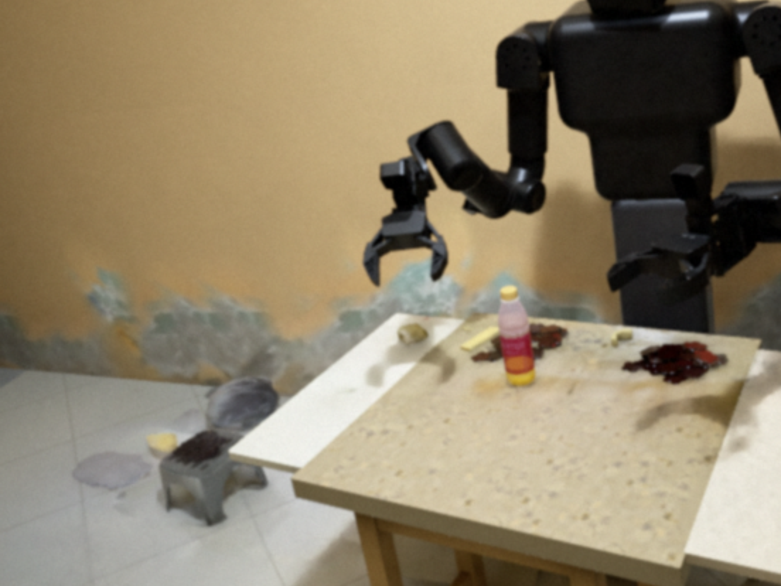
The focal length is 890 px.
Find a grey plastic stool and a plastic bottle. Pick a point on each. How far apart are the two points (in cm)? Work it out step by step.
Grey plastic stool: pixel (187, 472), depth ≈ 233.7 cm
Plastic bottle: pixel (515, 314), depth ≈ 154.9 cm
Gap in the image plane ≈ 94.4 cm
Depth gap = 233.7 − 154.9 = 78.8 cm
Distance = √(gap in the image plane² + depth gap²) = √(94.4² + 78.8²) = 123.0 cm
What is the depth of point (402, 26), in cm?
234.4
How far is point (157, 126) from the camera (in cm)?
279.1
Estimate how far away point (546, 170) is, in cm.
232.1
